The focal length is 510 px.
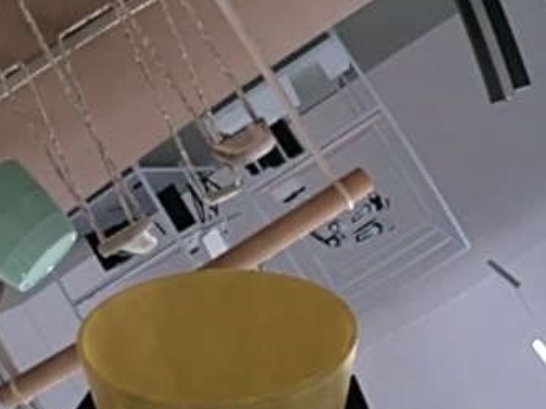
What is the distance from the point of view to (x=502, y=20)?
44.02 inches

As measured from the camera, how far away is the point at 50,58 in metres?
0.22

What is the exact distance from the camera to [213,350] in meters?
0.17

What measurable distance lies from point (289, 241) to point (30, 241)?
0.15 metres

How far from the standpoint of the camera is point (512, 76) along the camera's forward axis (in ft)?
3.71

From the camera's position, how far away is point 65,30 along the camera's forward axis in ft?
0.96

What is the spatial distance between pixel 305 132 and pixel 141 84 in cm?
28.7

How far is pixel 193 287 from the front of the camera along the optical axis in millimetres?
161

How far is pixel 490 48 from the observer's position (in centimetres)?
109.9

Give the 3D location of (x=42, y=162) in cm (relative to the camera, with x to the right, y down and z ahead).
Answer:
(-25.3, -4.4, 51.2)

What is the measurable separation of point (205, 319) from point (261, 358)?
23 mm

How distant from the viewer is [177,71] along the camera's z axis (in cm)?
51.2

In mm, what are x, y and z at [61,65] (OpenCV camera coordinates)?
(-160, -104, 349)
